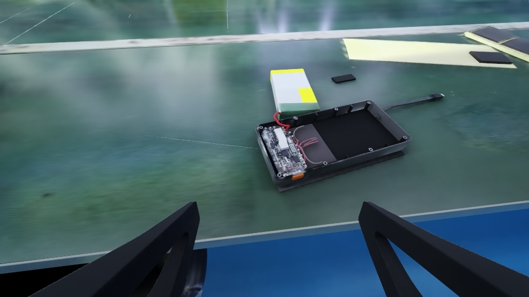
Question: At what distance from the camera does the open rectangular housing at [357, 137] appear? Answer in a sentence.
Answer: In camera coordinates, the open rectangular housing has a depth of 23 centimeters.

Question: At what distance from the camera does the dark grey flat cable appear? Answer in a sentence.
Answer: In camera coordinates, the dark grey flat cable has a depth of 29 centimeters.

Question: At what distance from the camera does pixel [388, 128] appear? Tell me briefly.
Answer: In camera coordinates, pixel [388, 128] has a depth of 24 centimeters.

